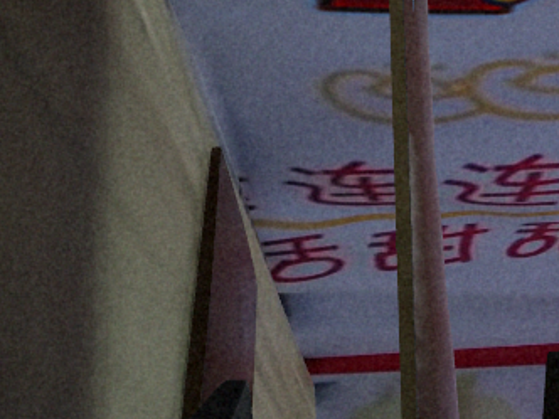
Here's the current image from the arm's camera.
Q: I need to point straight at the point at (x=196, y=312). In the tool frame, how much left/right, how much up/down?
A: Left 70 millimetres / down 125 millimetres
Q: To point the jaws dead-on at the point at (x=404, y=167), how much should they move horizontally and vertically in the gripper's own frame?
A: Right 1 millimetre, up 23 millimetres
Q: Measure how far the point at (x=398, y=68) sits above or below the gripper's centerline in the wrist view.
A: Up 34 millimetres
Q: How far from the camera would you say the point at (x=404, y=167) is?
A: Around 120 millimetres
